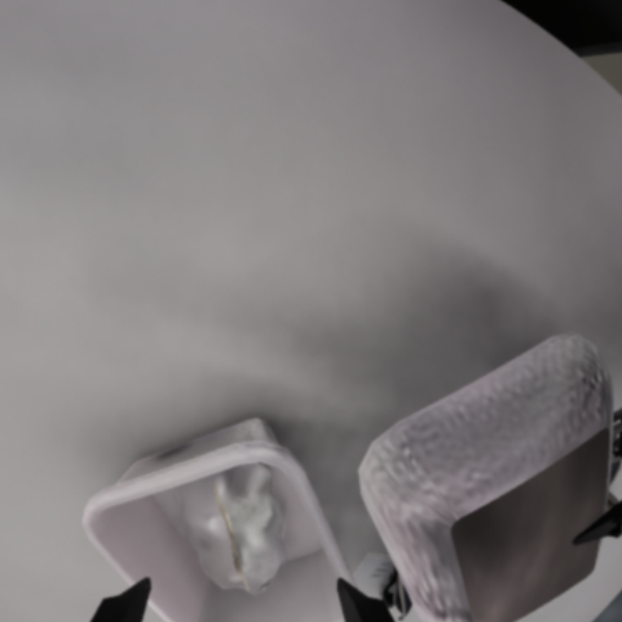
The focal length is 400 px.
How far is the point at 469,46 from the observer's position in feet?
0.908

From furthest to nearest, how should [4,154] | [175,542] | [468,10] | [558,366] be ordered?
[175,542] → [468,10] → [4,154] → [558,366]

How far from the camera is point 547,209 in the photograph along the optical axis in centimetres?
31.7

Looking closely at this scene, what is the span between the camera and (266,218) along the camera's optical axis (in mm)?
287

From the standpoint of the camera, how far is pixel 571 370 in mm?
186

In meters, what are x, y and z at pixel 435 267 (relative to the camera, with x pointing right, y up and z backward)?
(0.101, 0.037, -0.314)

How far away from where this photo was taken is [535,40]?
281 millimetres

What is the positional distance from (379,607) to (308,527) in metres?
0.250

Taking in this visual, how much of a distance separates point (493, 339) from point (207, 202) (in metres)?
0.265

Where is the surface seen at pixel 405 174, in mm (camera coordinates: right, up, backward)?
(74, 107, -294)

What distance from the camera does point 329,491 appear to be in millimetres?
348

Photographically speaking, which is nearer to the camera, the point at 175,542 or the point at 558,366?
the point at 558,366

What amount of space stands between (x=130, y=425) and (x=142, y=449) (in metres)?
0.025

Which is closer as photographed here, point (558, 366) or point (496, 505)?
point (496, 505)

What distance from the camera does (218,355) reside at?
0.304 metres

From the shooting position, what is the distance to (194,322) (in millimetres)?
296

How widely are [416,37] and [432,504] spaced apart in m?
0.331
